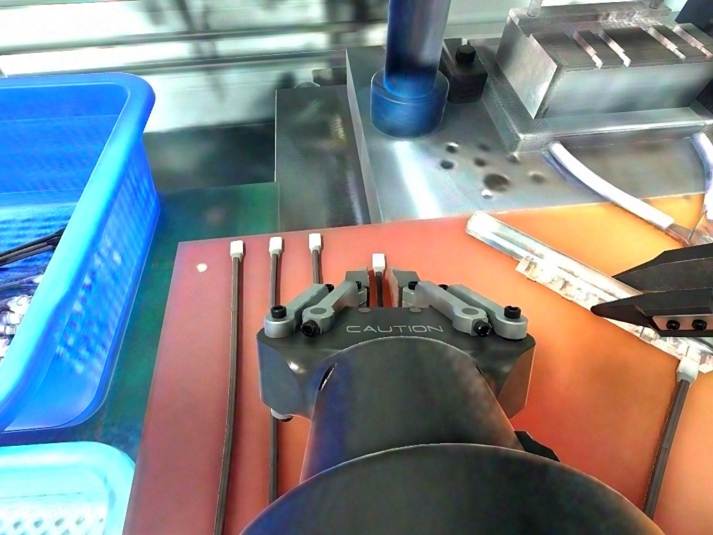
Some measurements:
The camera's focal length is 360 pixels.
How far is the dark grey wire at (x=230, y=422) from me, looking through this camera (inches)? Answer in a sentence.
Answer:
The distance from the camera to the dark grey wire at (x=230, y=422) is 7.2 in.
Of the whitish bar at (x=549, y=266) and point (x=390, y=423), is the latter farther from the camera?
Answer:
no
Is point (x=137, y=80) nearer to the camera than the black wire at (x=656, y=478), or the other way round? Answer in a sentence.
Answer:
Between point (x=137, y=80) and the black wire at (x=656, y=478), the nearer to the camera turns out to be the black wire at (x=656, y=478).
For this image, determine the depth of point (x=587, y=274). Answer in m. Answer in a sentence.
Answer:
Point (x=587, y=274) has a depth from the camera of 0.222 m.
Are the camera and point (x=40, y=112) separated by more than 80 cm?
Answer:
no
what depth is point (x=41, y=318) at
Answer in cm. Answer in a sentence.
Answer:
Relative to the camera, point (x=41, y=318) sits at a depth of 20.3 cm.
